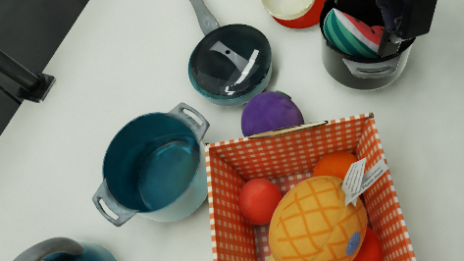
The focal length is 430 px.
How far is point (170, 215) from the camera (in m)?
0.487
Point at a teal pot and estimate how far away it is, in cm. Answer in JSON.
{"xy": [162, 158], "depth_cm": 56.7}
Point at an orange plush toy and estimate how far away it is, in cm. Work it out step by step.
Pixel: (335, 233)
Edges: (270, 222), (358, 252)
Size in pixels = sqrt((358 - 270)^2 + (252 - 222)^2) = 93 px
Actual size: about 8.4 cm
Depth = focal length * actual size / size in pixels = 430 * 8.4 / 93 = 38.8 cm
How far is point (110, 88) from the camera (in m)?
0.632
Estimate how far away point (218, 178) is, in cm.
45.4
